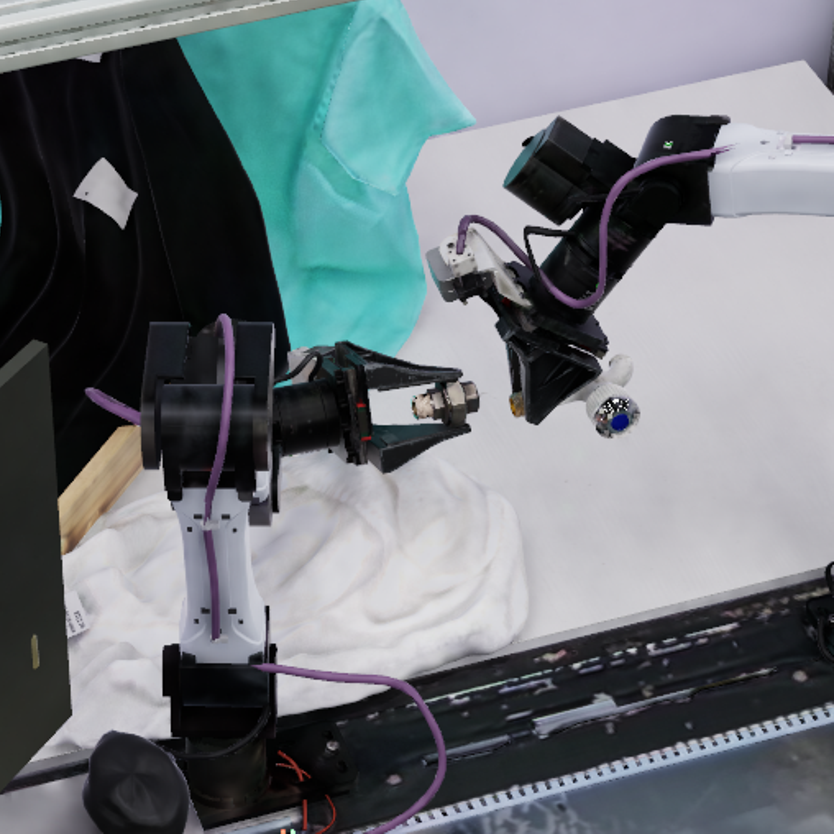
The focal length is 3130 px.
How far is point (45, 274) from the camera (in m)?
2.842
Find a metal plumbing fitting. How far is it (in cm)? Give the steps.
Location: (450, 399)
Opposite edges: (412, 411), (479, 398)
Span in the image = √((479 - 412)² + (411 - 398)²) = 68 px
Real span ≈ 5.5 cm
Distance from the camera = focal length · real span / span in the image = 3130 · 5.5 / 68 = 253.2 cm
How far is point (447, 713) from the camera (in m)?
2.551
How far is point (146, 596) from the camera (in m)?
2.659
